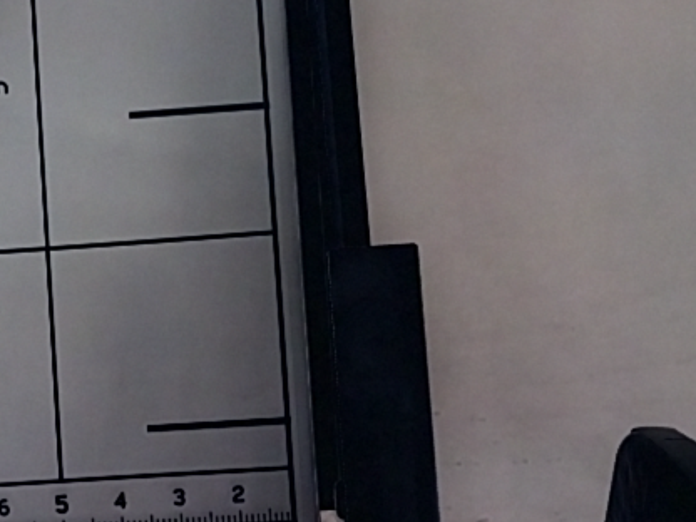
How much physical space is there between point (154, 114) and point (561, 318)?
9.3 cm

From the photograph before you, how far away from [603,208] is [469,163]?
0.028m

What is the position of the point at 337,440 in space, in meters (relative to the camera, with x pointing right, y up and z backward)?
(-0.002, -0.031, -0.212)

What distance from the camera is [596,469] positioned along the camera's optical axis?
0.821ft

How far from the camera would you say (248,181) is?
0.210 metres

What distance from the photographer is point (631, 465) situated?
0.391ft

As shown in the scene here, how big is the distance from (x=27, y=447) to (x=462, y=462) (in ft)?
0.290

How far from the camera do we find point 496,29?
0.251 metres

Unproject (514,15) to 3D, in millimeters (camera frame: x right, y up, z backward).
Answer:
(32, 49, -251)

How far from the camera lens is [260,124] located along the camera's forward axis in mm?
211

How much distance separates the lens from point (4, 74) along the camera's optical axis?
20.7 cm

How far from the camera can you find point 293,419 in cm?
20.9

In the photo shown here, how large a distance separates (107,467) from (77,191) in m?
0.048

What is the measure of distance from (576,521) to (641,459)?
0.453 ft

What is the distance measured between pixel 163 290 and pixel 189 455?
0.029 metres

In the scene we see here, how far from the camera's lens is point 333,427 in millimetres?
215

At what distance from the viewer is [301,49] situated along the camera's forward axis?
217mm

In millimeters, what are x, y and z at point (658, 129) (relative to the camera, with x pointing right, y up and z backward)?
(60, 26, -253)

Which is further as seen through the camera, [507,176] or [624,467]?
[507,176]
